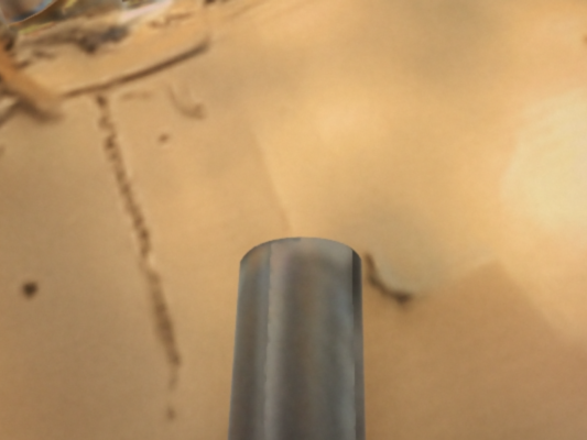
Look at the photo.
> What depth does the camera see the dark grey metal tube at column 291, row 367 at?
about 8.9 centimetres
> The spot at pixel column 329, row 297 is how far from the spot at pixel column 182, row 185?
about 13.4 centimetres
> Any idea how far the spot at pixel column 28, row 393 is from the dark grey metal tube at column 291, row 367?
about 13.5 centimetres
